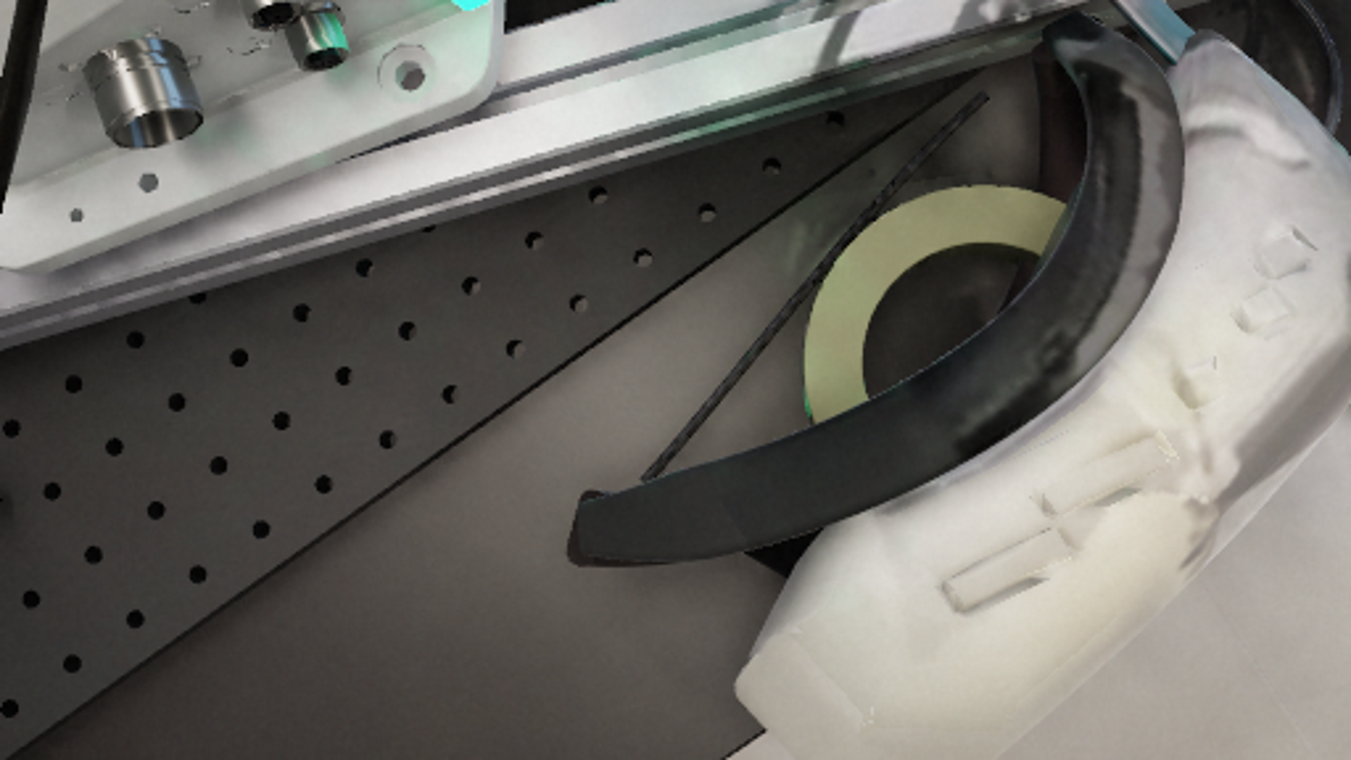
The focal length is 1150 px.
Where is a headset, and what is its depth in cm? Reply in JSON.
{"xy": [893, 523], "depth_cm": 28.6}
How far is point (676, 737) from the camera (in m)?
0.38
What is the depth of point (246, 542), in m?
0.38
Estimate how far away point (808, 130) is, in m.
0.37
